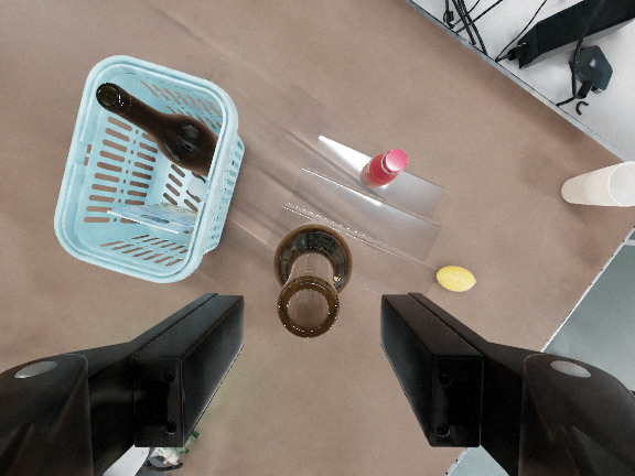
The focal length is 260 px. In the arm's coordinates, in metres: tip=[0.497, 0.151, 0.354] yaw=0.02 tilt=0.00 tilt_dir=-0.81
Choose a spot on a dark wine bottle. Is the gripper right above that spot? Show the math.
Dark wine bottle: at (173, 134)
Going straight down, the gripper lands at: (315, 244)
Gap right in the picture ≈ -0.204 m
Gap up in the picture ≈ 0.159 m
Picture right, in the arm's axes = (cos(yaw), sin(yaw)) = (cos(0.02), sin(0.02)) = (1.000, 0.020)
Picture up, in the arm's axes = (-sin(yaw), cos(yaw)) = (-0.020, 1.000)
Move = gap right × picture right + gap up × picture up = -0.204 × (1.000, 0.020) + 0.159 × (-0.020, 1.000) = (-0.207, 0.155) m
Goal = tip + move = (0.497, 0.151) + (-0.207, 0.155) = (0.290, 0.306) m
Length of the move = √((-0.207)² + 0.155²) = 0.259 m
Lined up (within 0.02 m)? 0.259 ≥ 0.02, so no
